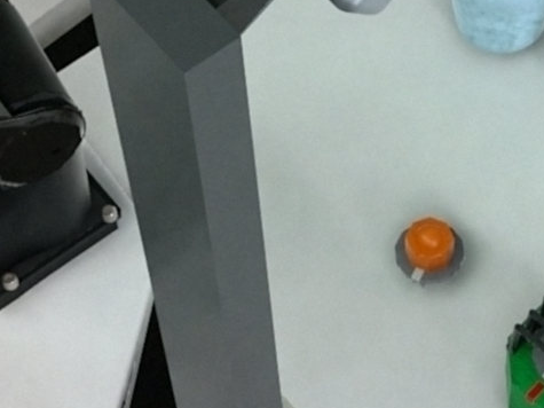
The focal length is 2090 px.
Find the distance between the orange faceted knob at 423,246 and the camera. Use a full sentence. The z-distance from the camera to the orange faceted knob at 423,246 is 1.20 m.
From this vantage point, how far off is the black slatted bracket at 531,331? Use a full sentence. Looking through the camera, the black slatted bracket at 531,331 is about 1.15 m away.
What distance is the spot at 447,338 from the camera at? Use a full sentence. The camera's distance to the spot at 447,338 comes out to 1.20 m.
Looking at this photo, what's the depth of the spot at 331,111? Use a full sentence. From where the picture was taken, the spot at 331,111 is about 1.29 m away.
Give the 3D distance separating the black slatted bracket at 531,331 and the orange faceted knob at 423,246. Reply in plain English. Straight-line distance, the black slatted bracket at 531,331 to the orange faceted knob at 423,246: 0.09 m.
